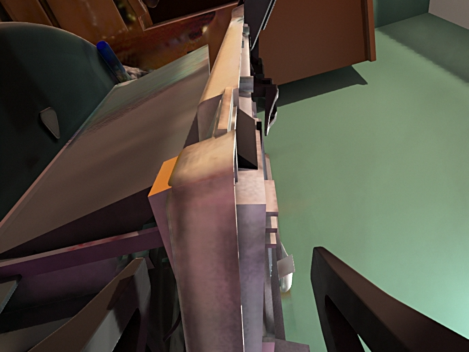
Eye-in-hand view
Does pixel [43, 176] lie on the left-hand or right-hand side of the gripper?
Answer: left
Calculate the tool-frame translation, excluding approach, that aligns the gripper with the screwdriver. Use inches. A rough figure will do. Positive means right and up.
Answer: (-5, 0)
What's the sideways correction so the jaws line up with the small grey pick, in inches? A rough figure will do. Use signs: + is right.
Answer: -6
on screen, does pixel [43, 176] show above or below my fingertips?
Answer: above
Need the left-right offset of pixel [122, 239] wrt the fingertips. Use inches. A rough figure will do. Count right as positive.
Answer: -2
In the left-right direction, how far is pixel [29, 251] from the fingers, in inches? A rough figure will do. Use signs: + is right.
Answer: -4
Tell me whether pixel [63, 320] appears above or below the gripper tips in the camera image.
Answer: below
